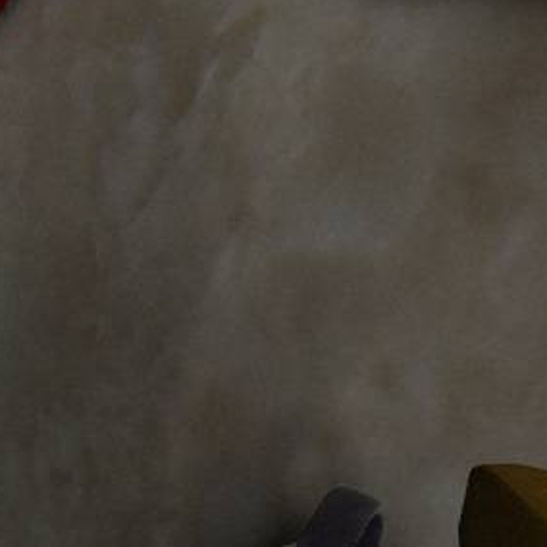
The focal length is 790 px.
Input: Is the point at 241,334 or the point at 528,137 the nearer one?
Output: the point at 528,137
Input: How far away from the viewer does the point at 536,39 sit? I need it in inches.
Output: about 10.2 inches
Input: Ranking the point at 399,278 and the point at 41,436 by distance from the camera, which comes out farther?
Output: the point at 41,436
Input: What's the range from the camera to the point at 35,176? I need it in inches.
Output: about 13.2 inches
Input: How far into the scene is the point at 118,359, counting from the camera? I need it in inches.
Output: about 12.8 inches
